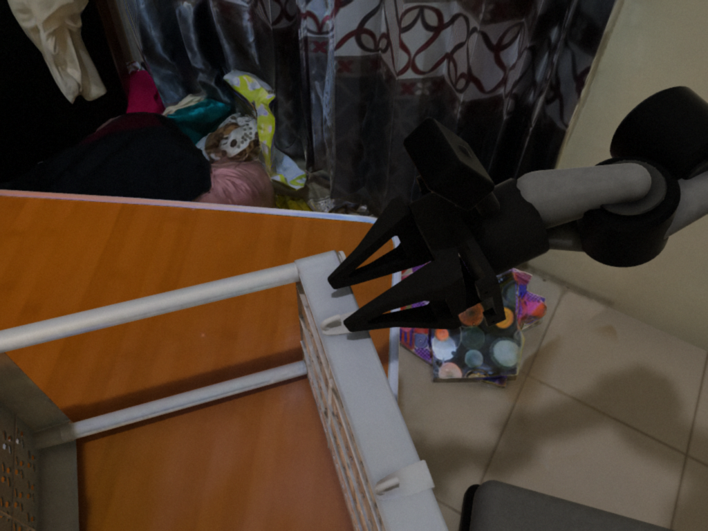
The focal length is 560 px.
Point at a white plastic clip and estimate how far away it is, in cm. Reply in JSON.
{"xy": [385, 489], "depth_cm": 33.6}
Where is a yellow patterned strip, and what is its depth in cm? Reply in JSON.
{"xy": [256, 87], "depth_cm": 159.1}
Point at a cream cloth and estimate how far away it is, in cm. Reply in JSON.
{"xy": [54, 34], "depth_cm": 137.3}
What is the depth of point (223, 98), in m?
1.76
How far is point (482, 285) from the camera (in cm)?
33.9
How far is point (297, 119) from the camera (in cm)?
168.0
